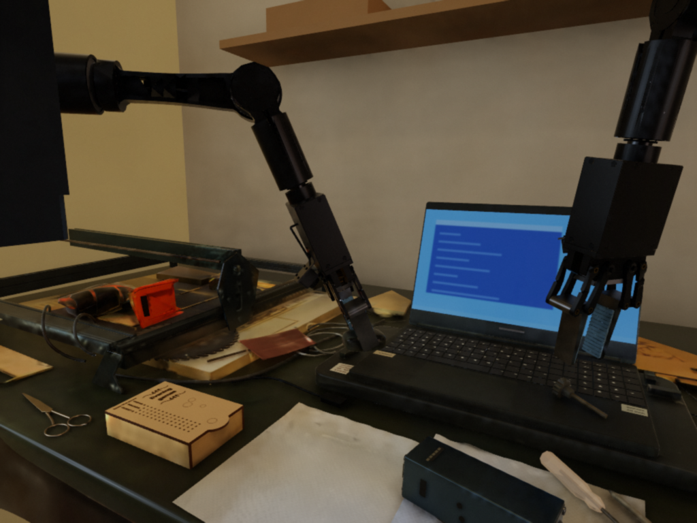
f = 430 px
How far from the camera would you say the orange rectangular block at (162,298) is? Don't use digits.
eight hundred thirty-four millimetres

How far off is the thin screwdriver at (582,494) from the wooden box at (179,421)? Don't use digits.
four hundred nine millimetres

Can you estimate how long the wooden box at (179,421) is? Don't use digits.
one hundred forty-one millimetres

